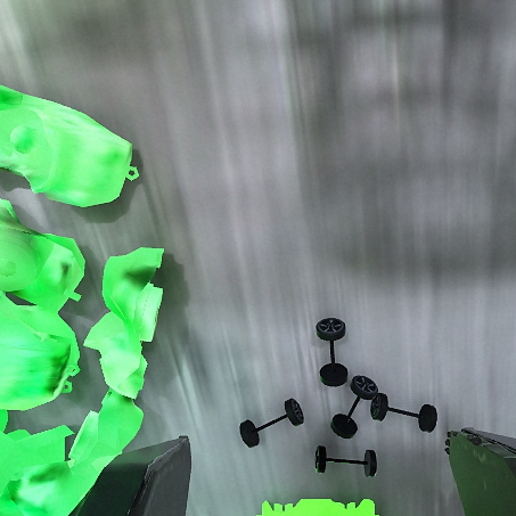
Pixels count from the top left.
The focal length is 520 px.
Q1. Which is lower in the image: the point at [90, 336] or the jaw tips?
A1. The jaw tips are lower in the image.

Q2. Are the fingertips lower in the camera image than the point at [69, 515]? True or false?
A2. False.

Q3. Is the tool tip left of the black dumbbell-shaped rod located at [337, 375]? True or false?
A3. True.

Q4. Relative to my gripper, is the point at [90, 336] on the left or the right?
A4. The point at [90, 336]? left.

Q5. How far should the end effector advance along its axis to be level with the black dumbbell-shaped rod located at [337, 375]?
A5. 11.4 centimetres along the approach axis.

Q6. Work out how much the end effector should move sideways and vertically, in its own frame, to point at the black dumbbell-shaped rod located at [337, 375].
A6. You'd move 1.6 centimetres to the right and 3.6 centimetres down.

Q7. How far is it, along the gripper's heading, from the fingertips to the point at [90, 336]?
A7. The point at [90, 336] is 9.8 centimetres ahead.

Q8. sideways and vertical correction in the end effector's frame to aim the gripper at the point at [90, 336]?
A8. To line the gripper up with the point at [90, 336] in its own frame, it should move 8.3 centimetres to the left and 1.3 centimetres down.

